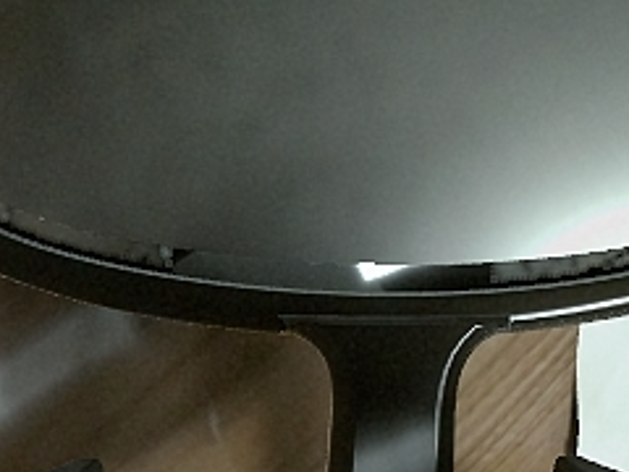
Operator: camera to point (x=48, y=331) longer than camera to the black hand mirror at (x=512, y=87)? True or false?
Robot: True.
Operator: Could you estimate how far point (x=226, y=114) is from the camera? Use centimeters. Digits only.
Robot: 9.8
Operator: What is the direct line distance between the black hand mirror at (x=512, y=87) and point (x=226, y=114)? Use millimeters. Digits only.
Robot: 46
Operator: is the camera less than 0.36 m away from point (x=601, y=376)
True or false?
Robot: True.
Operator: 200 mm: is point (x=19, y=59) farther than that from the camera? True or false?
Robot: False.
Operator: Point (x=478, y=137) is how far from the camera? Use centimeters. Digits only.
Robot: 9.8
